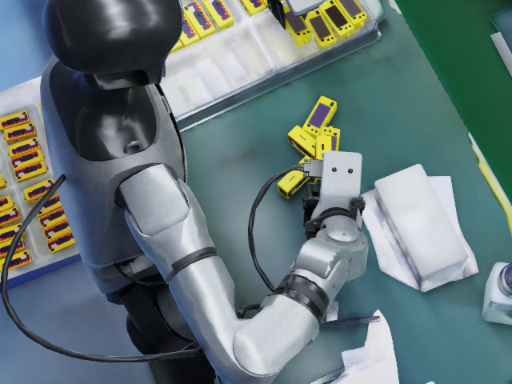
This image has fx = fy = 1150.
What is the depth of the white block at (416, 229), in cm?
154.3
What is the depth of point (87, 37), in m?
1.137
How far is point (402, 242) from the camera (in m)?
1.521
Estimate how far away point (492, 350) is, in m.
1.503
